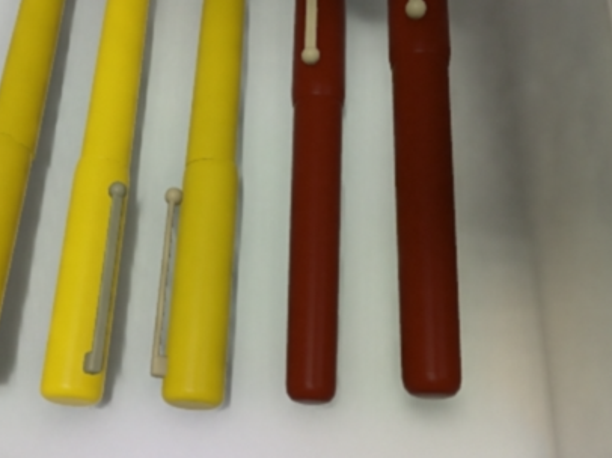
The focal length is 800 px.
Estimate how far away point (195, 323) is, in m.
0.185
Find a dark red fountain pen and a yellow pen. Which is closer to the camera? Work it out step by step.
Dark red fountain pen: pixel (321, 354), depth ≈ 18.2 cm
Yellow pen: pixel (32, 44), depth ≈ 22.0 cm
Comparison: 18.2 < 22.0
Answer: dark red fountain pen
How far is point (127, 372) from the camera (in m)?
0.196
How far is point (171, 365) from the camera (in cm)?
18.3
